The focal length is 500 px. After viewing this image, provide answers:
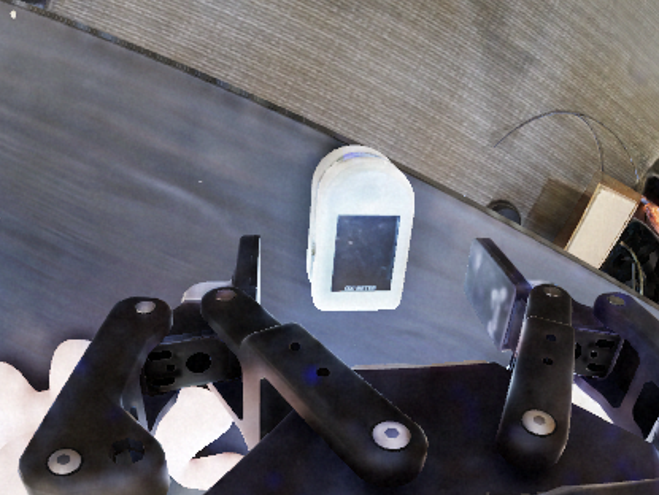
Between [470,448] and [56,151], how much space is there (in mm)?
195

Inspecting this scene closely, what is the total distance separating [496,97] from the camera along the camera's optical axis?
0.926 metres

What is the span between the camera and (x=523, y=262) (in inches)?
9.27

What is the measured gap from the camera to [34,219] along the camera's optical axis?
20.2 cm

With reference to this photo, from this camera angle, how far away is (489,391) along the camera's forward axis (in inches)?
3.61

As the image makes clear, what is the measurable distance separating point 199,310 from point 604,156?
1120 mm

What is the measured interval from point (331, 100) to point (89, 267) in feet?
2.463

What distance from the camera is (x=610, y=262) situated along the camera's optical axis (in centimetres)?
92.3

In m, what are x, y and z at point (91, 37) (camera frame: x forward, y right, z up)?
(0.172, -0.094, 0.084)

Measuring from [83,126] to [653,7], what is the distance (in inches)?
46.27

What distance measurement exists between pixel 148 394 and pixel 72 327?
0.475 ft

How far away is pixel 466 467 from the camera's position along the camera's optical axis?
74 mm

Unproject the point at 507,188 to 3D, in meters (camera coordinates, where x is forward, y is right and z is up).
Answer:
(1.010, 0.378, 0.121)

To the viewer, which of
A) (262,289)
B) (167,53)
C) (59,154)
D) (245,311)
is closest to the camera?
(245,311)

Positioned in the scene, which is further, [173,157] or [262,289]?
[262,289]

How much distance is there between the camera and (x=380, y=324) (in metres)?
0.242

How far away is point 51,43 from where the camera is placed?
0.559 ft

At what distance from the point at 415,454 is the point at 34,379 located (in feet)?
0.824

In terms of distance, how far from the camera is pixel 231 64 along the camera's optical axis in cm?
85.2

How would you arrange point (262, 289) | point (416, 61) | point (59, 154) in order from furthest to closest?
point (416, 61), point (262, 289), point (59, 154)

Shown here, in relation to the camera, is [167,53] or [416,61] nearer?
[167,53]

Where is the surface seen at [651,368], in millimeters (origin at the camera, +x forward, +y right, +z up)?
(101, 77, -30)

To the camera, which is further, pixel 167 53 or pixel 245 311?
pixel 167 53
